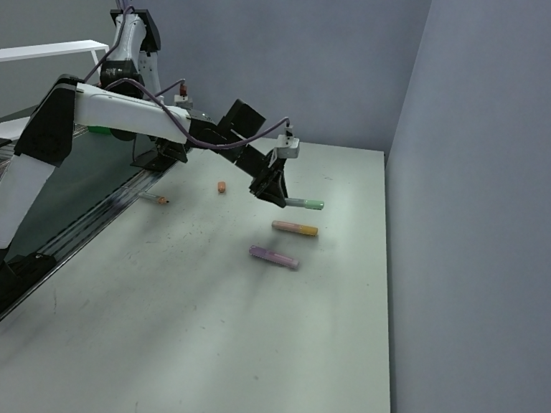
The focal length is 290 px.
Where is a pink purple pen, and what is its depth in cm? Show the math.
Pixel: (289, 262)
Endpoints: (265, 253), (299, 265)
Size in the image = √((299 − 265)² + (265 − 253)²) = 36 px
Real size ≈ 8.0 cm
Depth = focal length × real size ÷ size in the image = 290 × 8.0 ÷ 36 = 64.4 cm
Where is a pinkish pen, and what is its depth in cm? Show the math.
Pixel: (287, 226)
Endpoints: (272, 223), (301, 228)
Size in the image = √((301 − 272)² + (228 − 223)²) = 29 px
Real size ≈ 7.8 cm
Depth = focal length × real size ÷ size in the image = 290 × 7.8 ÷ 29 = 78.0 cm
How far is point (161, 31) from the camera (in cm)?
112.4
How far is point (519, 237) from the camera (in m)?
0.236
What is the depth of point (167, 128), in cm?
54.0
